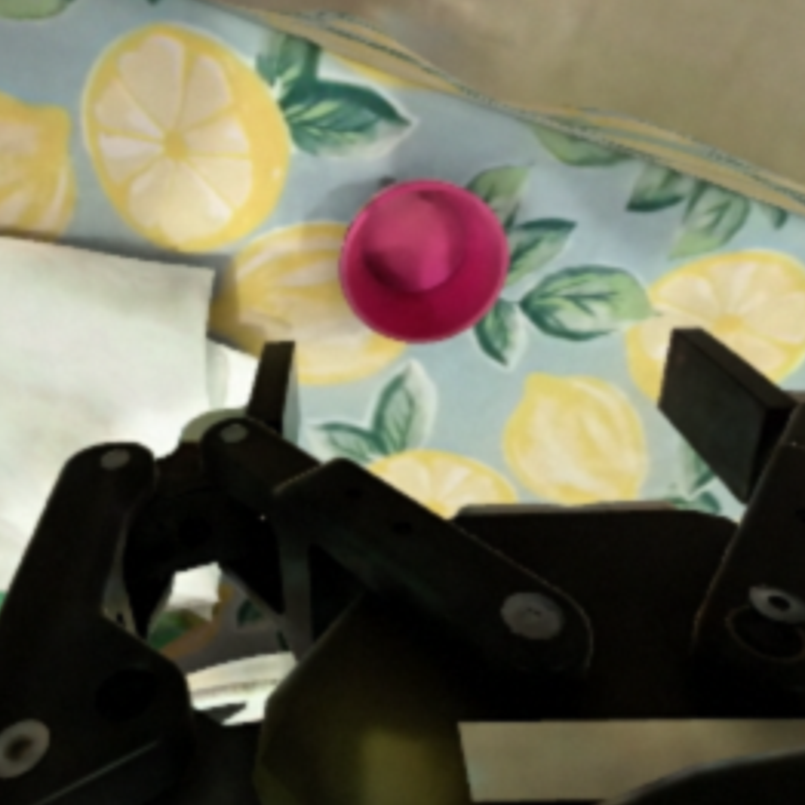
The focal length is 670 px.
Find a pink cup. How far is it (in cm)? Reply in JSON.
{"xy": [431, 238], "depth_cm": 25.8}
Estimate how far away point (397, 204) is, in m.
0.253
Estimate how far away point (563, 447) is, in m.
0.303
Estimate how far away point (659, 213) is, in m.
0.259
